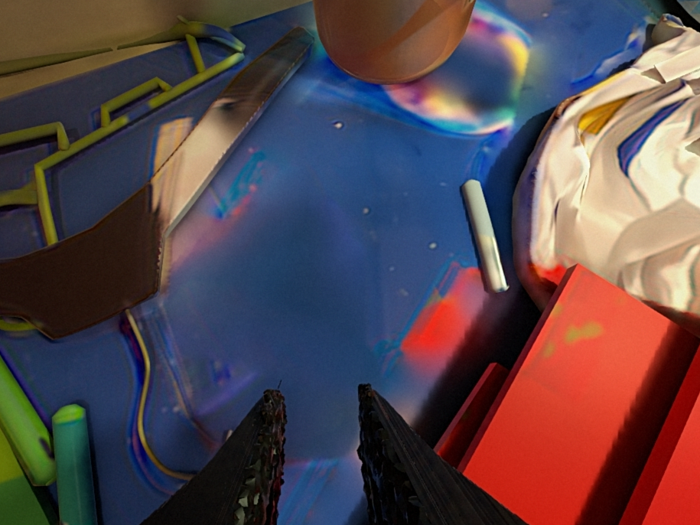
[request] Sideways and up-down adjustment to point the claw at the green marker pen? (in centimetres)
[reply] left by 14.3 cm / down by 7.1 cm
[request] How should I move, left or right, to get my gripper in line with the thin pale grey marker seen at [484, 226]?
[reply] right
[request] how far left-right is pixel [695, 124] relative to the hand
(in centimetres)
[reply] right by 18.3 cm
[request] Estimate how far from the lens the thin pale grey marker seen at [484, 226] is. (in centimetres)
[reply] approximately 19.1 cm
[request] What's the image-vertical offset of the thin pale grey marker seen at [484, 226] from the gripper's line in the wrist camera? (in centimetres)
[reply] up by 1.7 cm
